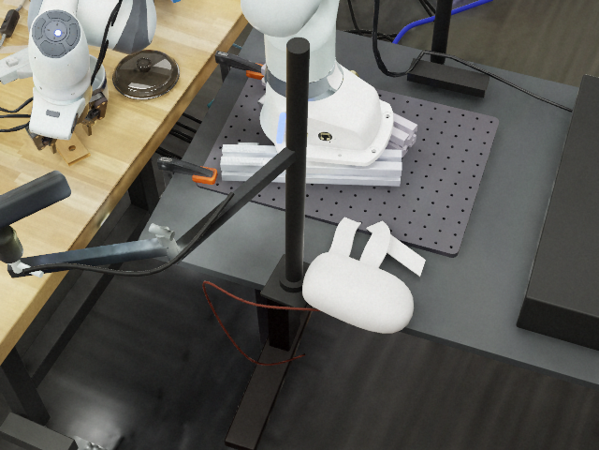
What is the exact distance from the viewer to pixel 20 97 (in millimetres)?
1886

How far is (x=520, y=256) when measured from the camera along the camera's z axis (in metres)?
1.656

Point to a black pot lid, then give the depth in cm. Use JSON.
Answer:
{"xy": [144, 79], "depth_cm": 187.8}

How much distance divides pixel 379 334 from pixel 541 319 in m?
0.935

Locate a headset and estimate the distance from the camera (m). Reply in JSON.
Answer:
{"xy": [328, 287], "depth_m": 1.541}

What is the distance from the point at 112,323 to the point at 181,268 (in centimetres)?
22.0

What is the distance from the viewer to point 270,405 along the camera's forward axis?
88.56 inches

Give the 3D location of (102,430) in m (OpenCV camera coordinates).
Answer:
(-0.444, 0.463, 2.317)

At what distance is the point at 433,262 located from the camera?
64.98 inches

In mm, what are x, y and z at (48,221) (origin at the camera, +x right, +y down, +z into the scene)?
(-419, -5, 1717)

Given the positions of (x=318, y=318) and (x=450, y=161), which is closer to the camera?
(x=450, y=161)

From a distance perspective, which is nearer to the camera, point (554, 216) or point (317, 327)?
point (554, 216)

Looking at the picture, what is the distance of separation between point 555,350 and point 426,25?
5.560ft

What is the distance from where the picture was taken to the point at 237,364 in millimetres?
2409

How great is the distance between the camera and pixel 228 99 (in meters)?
1.860

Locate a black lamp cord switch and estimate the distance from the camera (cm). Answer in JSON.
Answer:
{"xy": [11, 16], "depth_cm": 198.1}

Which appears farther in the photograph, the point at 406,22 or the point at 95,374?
the point at 406,22

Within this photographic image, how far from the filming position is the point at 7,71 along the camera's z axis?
1620 millimetres

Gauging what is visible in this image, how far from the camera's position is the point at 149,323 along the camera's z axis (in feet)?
8.131

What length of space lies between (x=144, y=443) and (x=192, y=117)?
96.3 centimetres
